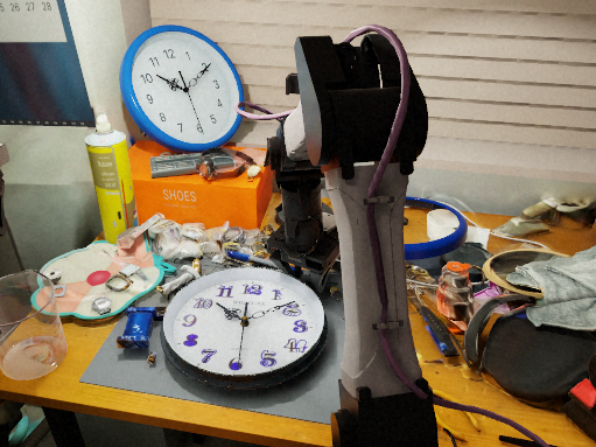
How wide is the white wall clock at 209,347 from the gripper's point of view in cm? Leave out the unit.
23.1

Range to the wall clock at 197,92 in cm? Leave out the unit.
106.6

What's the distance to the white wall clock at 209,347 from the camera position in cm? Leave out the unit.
70.3

